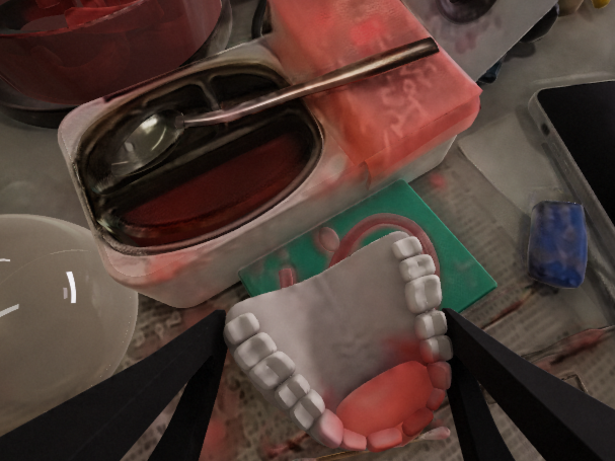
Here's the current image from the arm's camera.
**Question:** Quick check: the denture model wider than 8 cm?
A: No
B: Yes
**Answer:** A

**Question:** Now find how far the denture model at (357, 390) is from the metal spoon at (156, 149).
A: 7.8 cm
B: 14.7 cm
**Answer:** B

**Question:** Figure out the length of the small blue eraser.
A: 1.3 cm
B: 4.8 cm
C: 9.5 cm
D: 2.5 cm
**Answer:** B

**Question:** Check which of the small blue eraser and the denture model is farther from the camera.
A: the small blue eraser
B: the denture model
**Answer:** A

